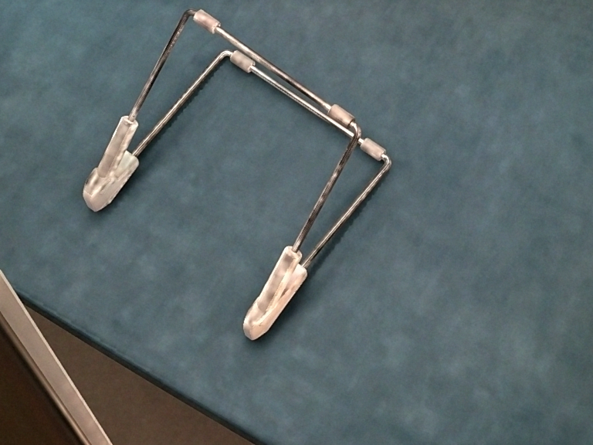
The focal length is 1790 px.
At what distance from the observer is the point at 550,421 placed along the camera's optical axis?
1148mm

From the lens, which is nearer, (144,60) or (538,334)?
(538,334)

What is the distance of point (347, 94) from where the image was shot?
1.239m

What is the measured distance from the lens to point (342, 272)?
119.3cm

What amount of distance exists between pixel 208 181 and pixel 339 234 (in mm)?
98

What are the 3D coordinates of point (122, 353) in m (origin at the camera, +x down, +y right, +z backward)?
(0.087, -0.115, -1.183)

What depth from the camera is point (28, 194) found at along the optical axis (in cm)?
122.7

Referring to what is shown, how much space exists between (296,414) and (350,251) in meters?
0.117

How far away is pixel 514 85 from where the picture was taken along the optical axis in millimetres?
1234

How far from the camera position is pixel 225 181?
48.09 inches

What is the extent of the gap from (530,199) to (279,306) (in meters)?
0.185

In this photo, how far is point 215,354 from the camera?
3.864 feet

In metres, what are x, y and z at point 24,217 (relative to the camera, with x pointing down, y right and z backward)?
(-0.003, -0.186, -1.221)

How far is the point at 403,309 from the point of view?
118.1 cm

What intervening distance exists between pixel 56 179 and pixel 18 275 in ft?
0.239

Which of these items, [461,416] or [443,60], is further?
[443,60]
